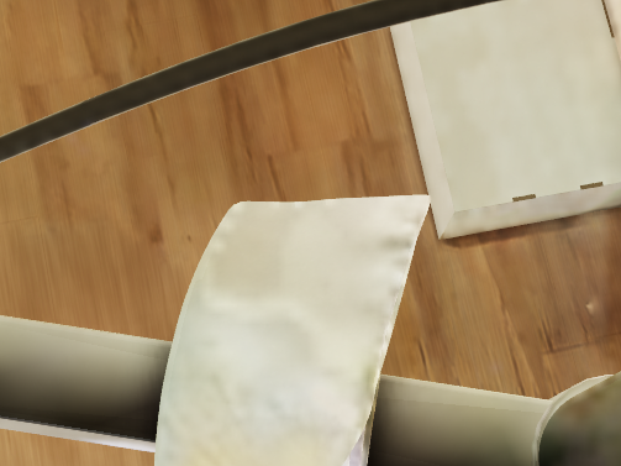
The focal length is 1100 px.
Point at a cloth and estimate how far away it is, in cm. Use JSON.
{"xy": [258, 345], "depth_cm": 20.1}
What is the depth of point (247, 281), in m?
0.211
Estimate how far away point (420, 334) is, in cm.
166.8
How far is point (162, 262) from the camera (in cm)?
168.7
